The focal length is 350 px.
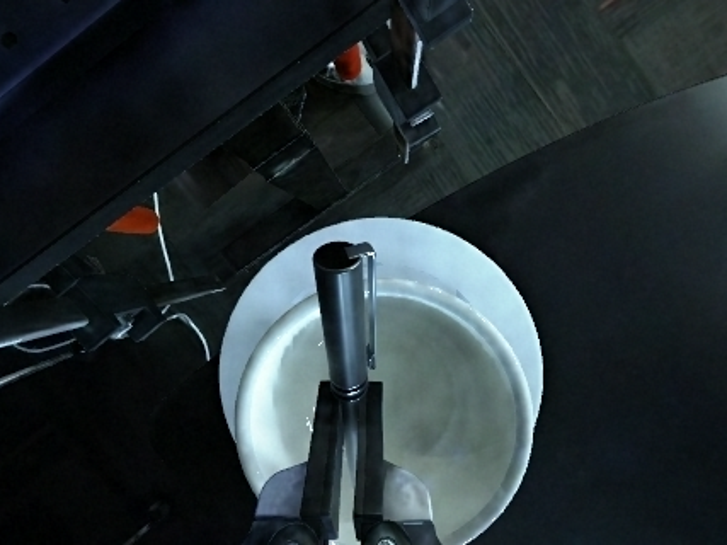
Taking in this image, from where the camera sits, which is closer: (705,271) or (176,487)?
(705,271)

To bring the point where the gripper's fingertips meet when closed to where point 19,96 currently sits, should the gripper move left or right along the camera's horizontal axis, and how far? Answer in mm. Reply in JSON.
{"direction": "left", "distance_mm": 118}

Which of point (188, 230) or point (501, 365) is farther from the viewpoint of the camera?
point (188, 230)

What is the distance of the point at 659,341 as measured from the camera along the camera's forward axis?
0.21 metres

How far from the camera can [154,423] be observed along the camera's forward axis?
23.0cm

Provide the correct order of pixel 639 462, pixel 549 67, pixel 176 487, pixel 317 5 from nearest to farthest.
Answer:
pixel 317 5
pixel 639 462
pixel 549 67
pixel 176 487

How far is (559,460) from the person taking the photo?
0.22 meters

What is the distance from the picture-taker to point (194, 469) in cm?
23.1

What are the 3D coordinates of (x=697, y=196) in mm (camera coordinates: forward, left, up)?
(200, -198, 45)

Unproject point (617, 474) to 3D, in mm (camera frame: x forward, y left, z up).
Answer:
(216, -161, -128)

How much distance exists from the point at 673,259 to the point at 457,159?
753 mm

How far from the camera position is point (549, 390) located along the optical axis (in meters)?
0.21

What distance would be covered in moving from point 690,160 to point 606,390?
0.15 m

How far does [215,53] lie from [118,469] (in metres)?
1.26

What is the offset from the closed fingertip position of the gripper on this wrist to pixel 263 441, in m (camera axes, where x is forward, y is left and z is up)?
(0.049, 0.043, -0.038)

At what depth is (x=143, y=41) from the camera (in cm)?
13.4

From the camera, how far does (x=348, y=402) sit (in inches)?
4.15

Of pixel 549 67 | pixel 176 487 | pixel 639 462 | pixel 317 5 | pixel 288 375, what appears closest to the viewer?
pixel 317 5

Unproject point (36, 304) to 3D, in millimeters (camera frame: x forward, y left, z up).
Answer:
(170, 153, -15)

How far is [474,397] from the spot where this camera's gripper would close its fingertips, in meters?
0.10

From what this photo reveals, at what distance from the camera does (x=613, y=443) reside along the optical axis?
0.21 metres

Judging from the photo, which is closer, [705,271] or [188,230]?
[705,271]

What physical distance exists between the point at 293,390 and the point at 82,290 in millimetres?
122

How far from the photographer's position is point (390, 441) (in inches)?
8.13

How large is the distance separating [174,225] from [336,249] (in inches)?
40.00

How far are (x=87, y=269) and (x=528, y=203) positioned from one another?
0.26 metres

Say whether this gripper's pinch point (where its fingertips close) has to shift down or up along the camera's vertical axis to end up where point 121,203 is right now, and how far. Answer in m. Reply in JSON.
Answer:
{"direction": "up", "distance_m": 0.069}
